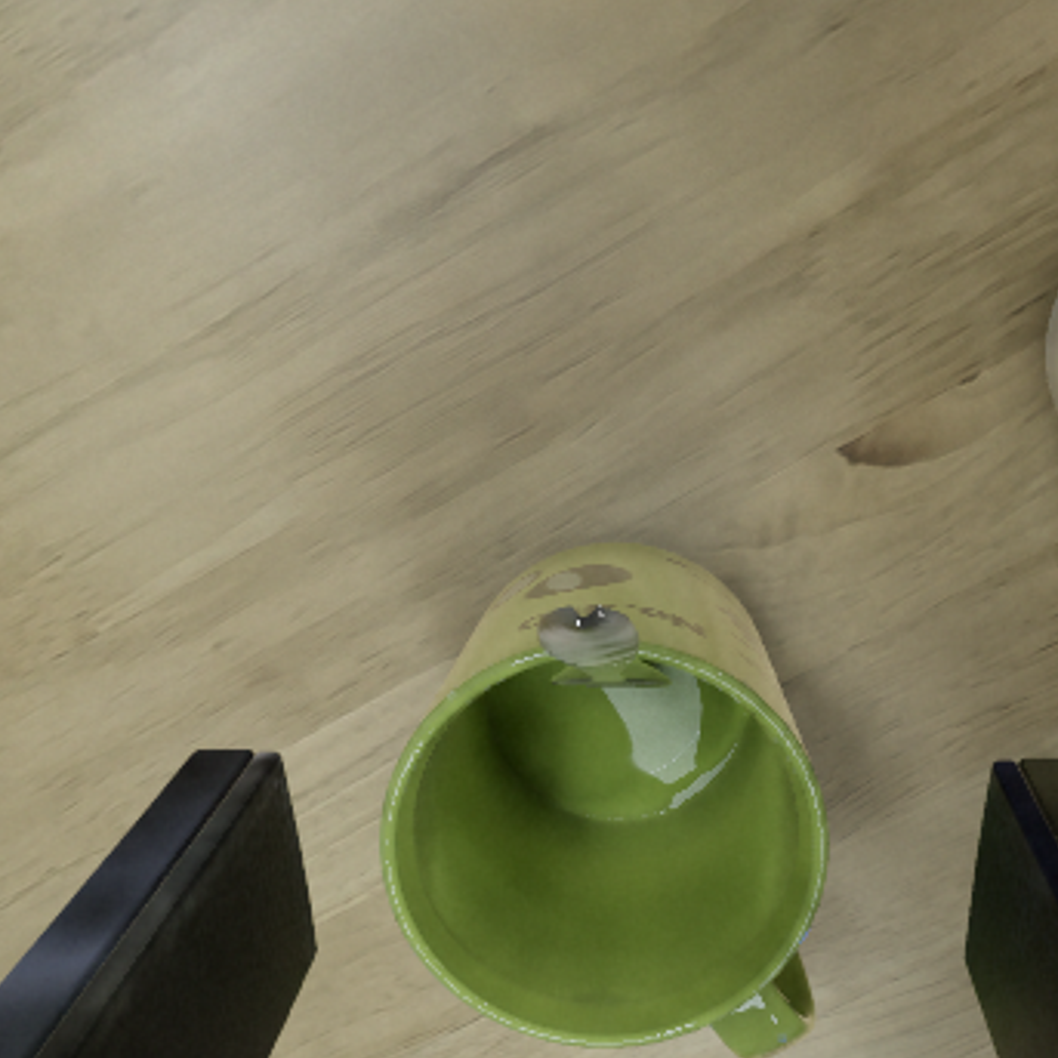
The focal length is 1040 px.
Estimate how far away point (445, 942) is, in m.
0.206
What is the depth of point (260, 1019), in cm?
7.9
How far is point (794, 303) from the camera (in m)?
0.260
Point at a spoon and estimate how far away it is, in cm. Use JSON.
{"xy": [606, 636], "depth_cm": 12.1}
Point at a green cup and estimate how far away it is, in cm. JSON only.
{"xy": [673, 868], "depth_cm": 26.5}
